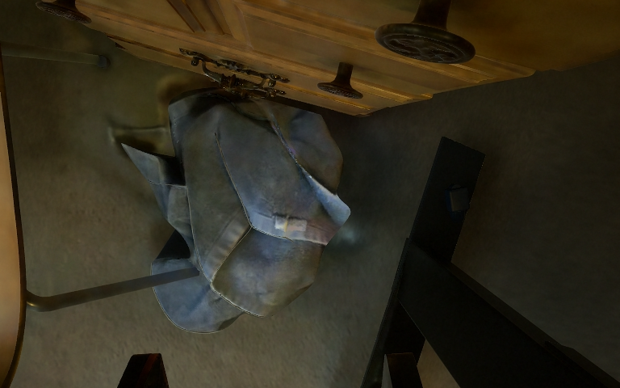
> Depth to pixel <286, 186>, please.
62.9 cm
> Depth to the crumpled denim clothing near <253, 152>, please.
65.2 cm
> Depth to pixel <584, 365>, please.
35.2 cm
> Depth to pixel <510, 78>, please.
25.3 cm
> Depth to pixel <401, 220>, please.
85.6 cm
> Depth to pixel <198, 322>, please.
70.6 cm
